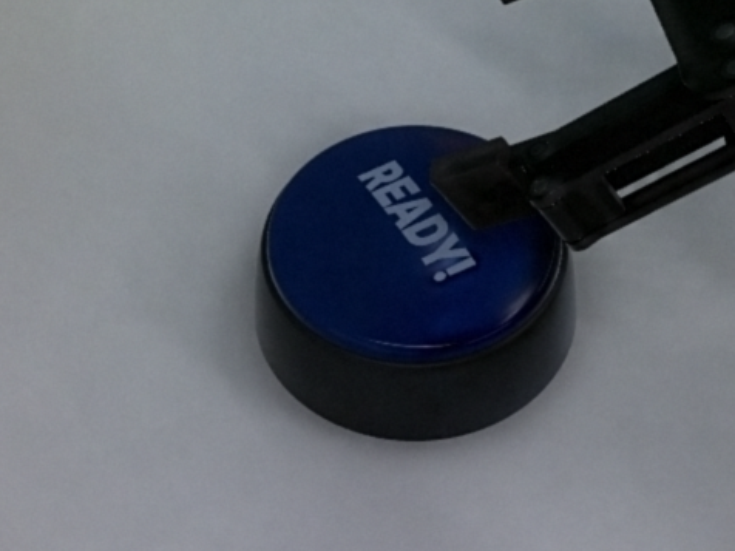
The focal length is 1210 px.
(1) Camera-to-spot at (692, 175) range, in mm? Digits only.
Solution: 237
(2) What's the distance from my viewpoint to the spot at (149, 162), in mm? Digits only.
Solution: 371
(3) the depth at the spot at (300, 22), in mm? Digits only.
Solution: 407
(4) The spot at (687, 385) vs the spot at (606, 155): is the first one farther from the camera? Answer yes or no.
Solution: yes
